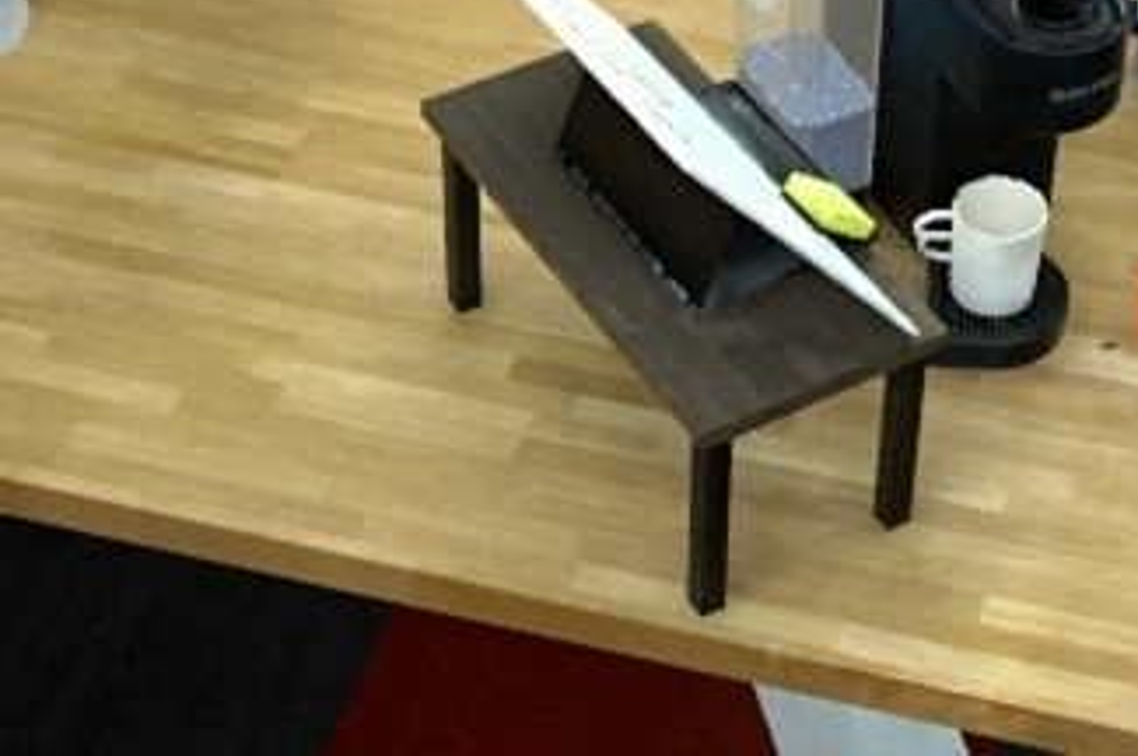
Looking at the picture, what's the actual width of the white mug? A rough figure will do. Spell it out.
Answer:
Nine centimetres.
Checking: how far is the dark brown small stool from my camera right now? A rough figure will do. Spell it out.
Answer:
Two hundred forty-three centimetres.
Can you tell how far the black coffee machine is from the camera? A rough figure will do. Spell it out.
Answer:
Two hundred forty-five centimetres.
